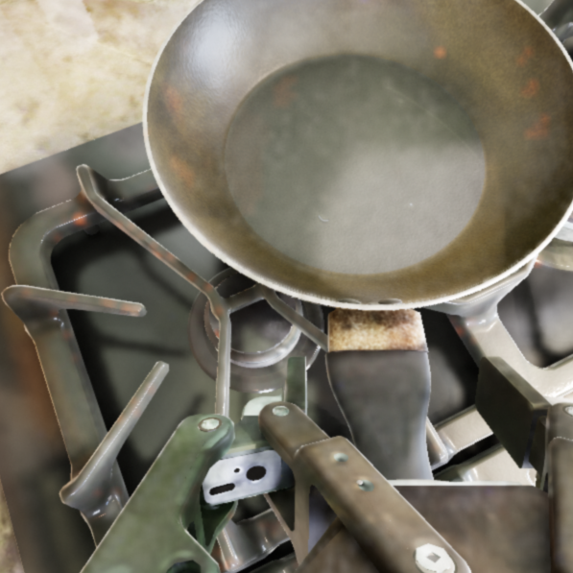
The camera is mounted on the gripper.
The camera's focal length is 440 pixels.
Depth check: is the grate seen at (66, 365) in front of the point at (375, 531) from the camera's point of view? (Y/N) N
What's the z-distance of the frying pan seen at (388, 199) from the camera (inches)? Roughly 9.1 in
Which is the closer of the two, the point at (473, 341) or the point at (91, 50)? The point at (473, 341)
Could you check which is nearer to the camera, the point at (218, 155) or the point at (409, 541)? The point at (409, 541)
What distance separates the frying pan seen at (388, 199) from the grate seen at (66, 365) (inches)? Roughly 7.5 in
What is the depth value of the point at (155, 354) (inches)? Roughly 10.3 in
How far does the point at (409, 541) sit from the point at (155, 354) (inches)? Roughly 8.5 in
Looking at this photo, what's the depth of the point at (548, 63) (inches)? Roughly 8.8 in
